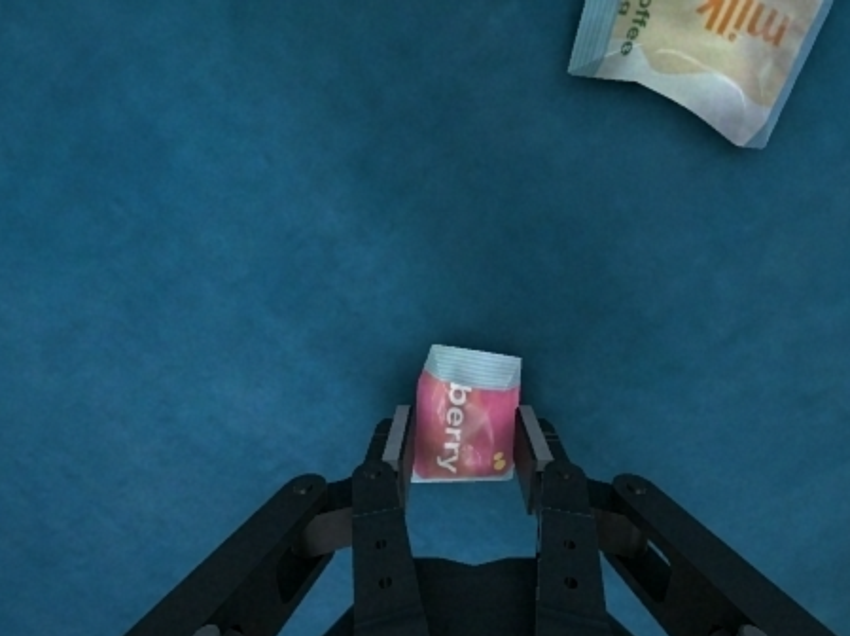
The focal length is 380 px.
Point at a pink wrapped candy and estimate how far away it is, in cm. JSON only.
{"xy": [472, 428], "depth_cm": 14.0}
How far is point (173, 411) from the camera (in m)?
0.17
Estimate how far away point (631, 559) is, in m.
0.10
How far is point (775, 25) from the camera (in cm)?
10.8
